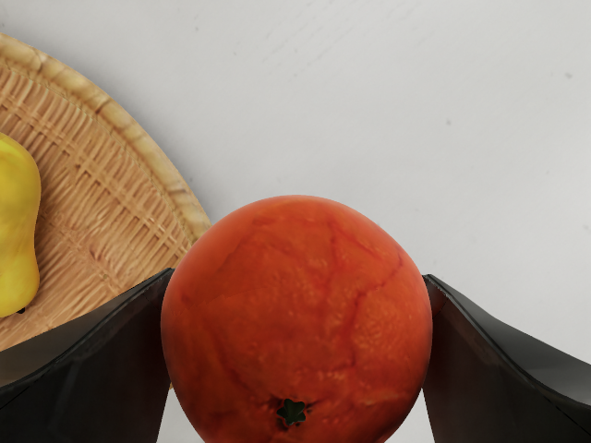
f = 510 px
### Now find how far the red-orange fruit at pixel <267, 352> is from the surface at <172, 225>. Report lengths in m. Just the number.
0.155

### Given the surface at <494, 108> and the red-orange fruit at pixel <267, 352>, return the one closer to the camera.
red-orange fruit at pixel <267, 352>

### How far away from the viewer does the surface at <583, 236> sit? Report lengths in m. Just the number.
0.251

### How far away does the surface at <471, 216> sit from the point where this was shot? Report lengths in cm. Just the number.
25.3

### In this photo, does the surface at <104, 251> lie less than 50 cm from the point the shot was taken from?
Yes

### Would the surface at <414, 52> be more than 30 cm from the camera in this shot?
No

